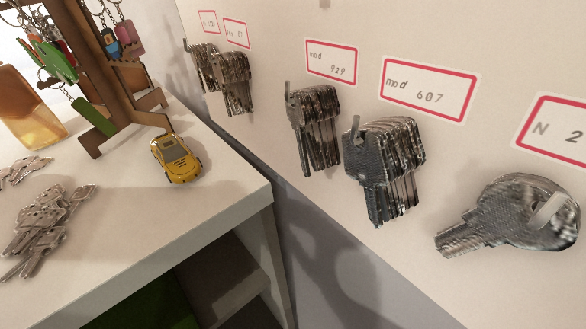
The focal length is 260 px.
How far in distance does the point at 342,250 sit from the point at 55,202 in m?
0.283

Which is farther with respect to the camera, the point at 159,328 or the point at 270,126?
the point at 159,328

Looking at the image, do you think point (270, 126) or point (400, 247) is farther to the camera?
point (270, 126)

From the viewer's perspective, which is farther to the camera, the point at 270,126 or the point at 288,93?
the point at 270,126

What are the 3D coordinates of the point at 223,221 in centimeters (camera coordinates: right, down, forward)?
(-6.5, 5.4, 23.9)

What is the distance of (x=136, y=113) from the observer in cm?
32.3

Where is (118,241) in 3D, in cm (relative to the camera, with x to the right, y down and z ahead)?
(-14.7, 6.4, 21.5)

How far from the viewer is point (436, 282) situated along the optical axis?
0.139 m

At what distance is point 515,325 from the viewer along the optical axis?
0.369 ft

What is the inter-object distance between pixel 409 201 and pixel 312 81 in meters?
0.082

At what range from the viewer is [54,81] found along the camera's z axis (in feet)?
0.827

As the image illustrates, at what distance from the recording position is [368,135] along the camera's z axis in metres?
0.097

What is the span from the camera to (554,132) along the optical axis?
73 millimetres

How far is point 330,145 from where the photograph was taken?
148 millimetres

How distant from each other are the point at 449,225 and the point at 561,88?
0.068 metres

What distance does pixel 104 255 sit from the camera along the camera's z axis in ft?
0.674

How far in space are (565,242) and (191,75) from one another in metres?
0.402
